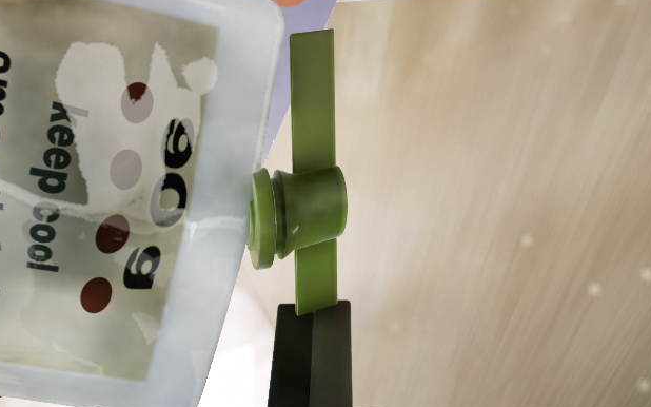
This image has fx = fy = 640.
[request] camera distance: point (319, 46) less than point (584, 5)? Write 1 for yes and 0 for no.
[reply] 1
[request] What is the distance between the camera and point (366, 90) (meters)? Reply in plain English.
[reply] I'd estimate 1.230 metres.
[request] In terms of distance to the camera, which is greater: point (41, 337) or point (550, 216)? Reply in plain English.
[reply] I think point (550, 216).
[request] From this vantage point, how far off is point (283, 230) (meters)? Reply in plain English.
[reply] That's 0.112 metres.
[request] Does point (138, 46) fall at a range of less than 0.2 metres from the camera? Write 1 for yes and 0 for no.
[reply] 1
